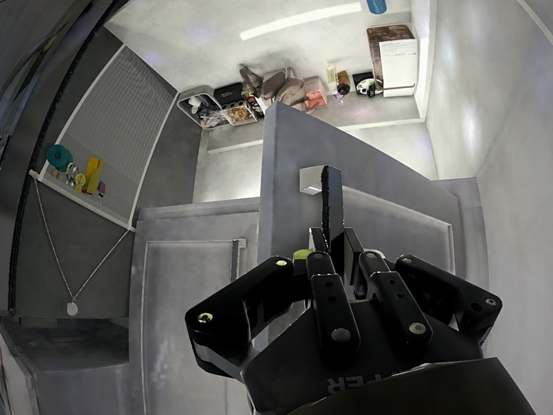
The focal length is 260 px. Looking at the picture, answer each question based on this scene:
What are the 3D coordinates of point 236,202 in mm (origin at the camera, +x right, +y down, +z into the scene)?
(-87, -12, 579)

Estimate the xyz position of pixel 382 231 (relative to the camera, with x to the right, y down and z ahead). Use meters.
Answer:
(0.104, 0.024, 0.246)

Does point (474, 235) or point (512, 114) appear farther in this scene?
point (474, 235)

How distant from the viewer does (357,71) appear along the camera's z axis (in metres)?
0.772

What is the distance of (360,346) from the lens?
0.072m

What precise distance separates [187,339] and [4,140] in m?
0.636

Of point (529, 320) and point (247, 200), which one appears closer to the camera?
point (529, 320)

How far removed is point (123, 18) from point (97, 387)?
1028 mm

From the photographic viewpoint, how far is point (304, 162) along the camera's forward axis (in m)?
0.196

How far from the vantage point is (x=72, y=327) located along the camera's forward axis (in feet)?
2.536

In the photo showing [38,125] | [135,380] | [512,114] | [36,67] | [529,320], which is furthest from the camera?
[36,67]

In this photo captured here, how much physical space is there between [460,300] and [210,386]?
0.563m

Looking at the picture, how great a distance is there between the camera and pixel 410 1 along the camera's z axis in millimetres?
475

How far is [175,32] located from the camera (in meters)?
0.618

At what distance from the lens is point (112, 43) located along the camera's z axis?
1.978ft

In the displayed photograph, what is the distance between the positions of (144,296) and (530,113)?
0.832m

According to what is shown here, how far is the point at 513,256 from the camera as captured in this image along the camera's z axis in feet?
0.846
